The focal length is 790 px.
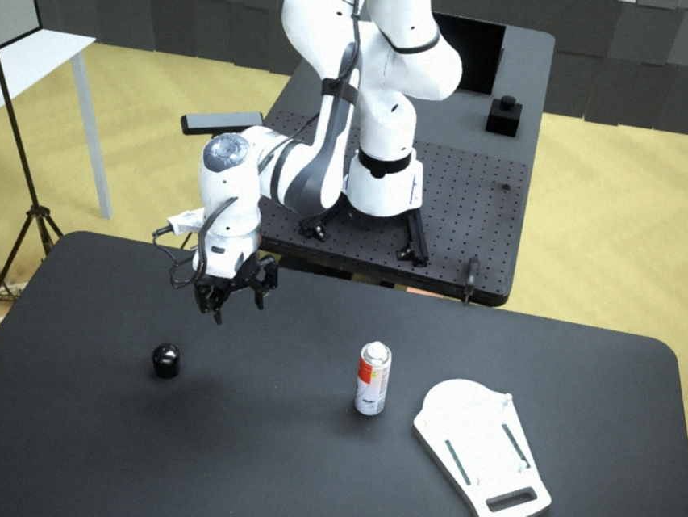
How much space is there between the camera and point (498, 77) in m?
2.27

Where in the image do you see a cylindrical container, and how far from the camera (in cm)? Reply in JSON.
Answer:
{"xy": [378, 363], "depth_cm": 132.0}

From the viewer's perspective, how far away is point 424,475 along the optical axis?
4.381 feet

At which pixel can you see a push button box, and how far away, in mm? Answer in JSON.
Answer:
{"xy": [504, 114], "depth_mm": 2027}

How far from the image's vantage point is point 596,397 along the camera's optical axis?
1476 millimetres

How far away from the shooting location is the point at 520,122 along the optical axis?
6.928 ft

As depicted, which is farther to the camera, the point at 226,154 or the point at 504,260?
the point at 504,260

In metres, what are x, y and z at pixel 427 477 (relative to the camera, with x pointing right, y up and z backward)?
(0.141, -0.367, -1.333)

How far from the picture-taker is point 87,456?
131.8 cm

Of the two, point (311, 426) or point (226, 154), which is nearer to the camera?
point (226, 154)

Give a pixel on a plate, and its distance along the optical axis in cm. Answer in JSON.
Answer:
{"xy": [483, 472], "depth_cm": 132.2}

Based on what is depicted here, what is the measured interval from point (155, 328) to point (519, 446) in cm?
71.2

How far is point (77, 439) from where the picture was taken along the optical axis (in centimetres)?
134.0

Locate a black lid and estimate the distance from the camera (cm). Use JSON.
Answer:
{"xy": [168, 360], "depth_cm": 141.6}

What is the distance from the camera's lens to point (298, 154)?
3.790ft

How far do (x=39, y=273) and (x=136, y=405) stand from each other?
0.41 meters

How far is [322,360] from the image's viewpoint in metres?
1.50

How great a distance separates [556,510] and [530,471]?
0.07 meters

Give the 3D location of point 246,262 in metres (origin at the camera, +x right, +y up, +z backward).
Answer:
(-0.152, -0.006, -1.227)

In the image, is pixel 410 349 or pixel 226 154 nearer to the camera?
pixel 226 154

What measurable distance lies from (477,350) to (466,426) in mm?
195
